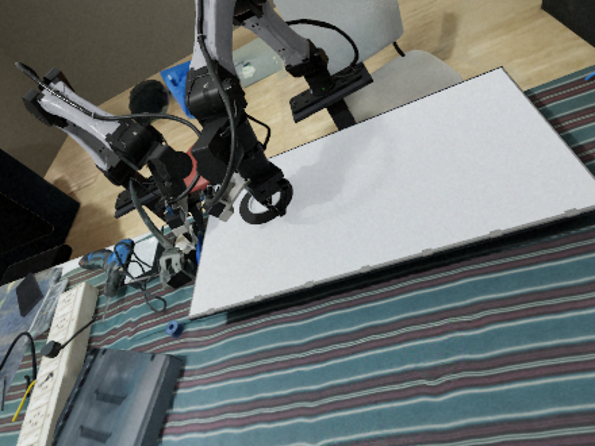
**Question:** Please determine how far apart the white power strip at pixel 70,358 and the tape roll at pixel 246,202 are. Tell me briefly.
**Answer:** That's roughly 51 cm.

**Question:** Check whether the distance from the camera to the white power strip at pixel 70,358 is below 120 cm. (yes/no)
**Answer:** yes

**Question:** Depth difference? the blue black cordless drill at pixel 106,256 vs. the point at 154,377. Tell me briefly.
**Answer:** Around 29 cm deeper.

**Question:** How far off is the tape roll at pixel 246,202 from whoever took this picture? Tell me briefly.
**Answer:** Roughly 84 cm from the viewpoint.

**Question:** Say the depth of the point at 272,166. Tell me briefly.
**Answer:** The depth is 71 cm.

